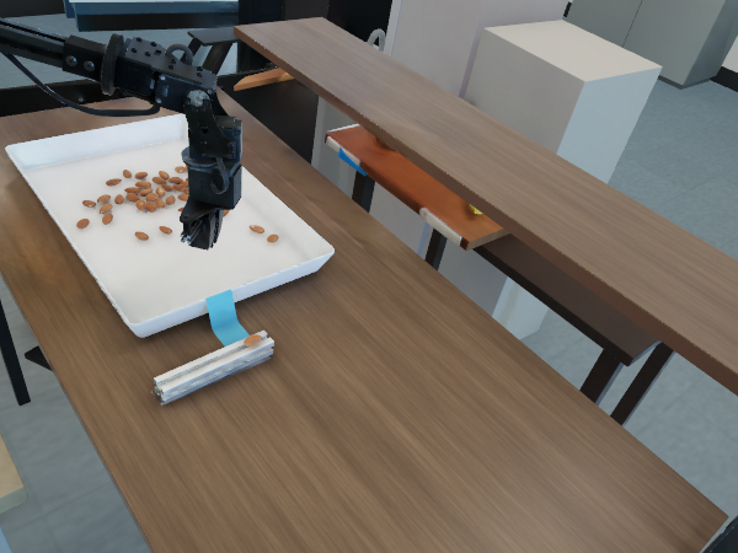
Estimate the camera's range to the white aluminium profile bar at pixel (187, 384). Use inches.
22.8
camera to the white tray at pixel (110, 252) distance pls
Use inches.
28.5
In terms of depth, which comes first from the camera: the surface at (543, 261) or the surface at (668, 323)?
surface at (668, 323)
How far is the surface at (555, 468) from where the picture was taken? Use inches.
23.4
How far away from the viewer does the surface at (652, 253) sit? Use inches.
28.2
Please tell me the depth of the surface at (543, 482) as seen from the camera. Use inches.
22.9
Estimate the distance from the camera to the surface at (577, 242). Use inches.
27.9
Say the depth of the surface at (731, 344). Use inches.
24.0
